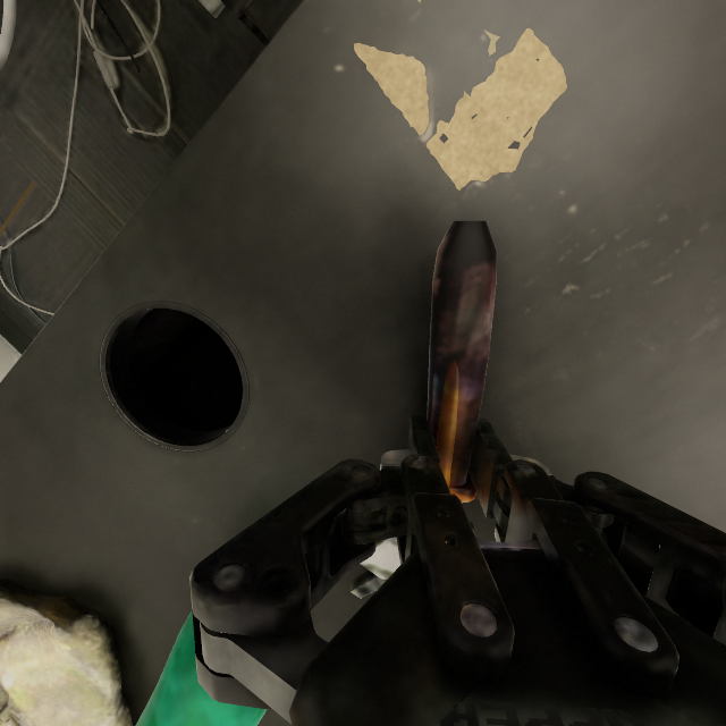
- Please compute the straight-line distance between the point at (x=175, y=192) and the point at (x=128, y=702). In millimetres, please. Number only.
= 343
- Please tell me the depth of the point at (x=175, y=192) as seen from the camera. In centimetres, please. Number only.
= 17.4
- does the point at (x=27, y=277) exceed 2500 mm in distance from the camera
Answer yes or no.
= no
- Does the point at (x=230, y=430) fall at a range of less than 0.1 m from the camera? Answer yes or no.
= no
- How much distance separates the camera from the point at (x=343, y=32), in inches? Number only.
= 5.8
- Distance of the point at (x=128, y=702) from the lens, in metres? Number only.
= 0.285
